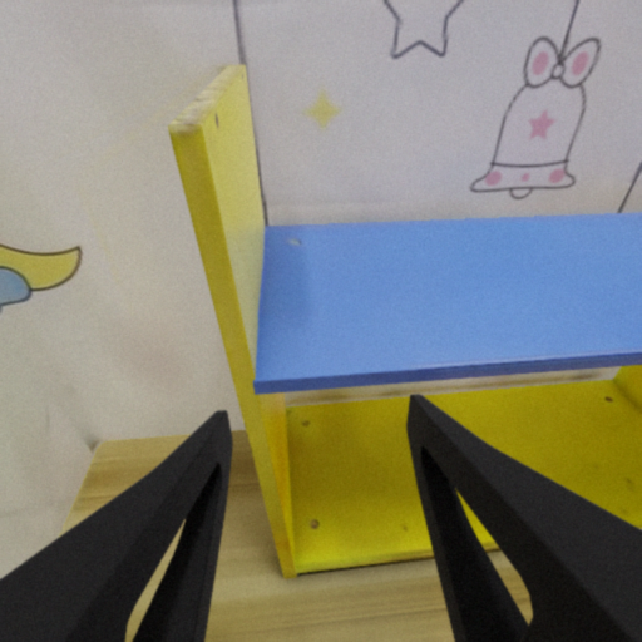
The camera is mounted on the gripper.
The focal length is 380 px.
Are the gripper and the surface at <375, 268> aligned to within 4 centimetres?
no
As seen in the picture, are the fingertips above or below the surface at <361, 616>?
above
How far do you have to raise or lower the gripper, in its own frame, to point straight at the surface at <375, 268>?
4.0 centimetres down
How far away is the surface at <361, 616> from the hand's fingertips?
36.7 centimetres
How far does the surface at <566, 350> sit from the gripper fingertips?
21.0 centimetres
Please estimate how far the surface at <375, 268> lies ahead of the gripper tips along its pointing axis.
21.5 centimetres
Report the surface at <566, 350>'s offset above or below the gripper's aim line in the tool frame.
5.8 centimetres down
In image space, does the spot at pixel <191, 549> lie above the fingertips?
no
